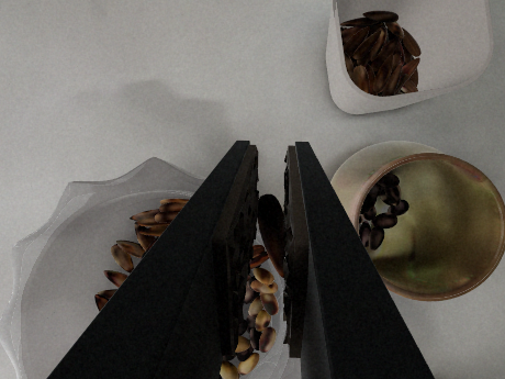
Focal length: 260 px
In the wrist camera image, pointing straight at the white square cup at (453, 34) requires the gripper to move up.
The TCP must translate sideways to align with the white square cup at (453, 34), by 87 millimetres to the right.
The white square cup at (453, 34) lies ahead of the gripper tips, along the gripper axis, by 73 millimetres.
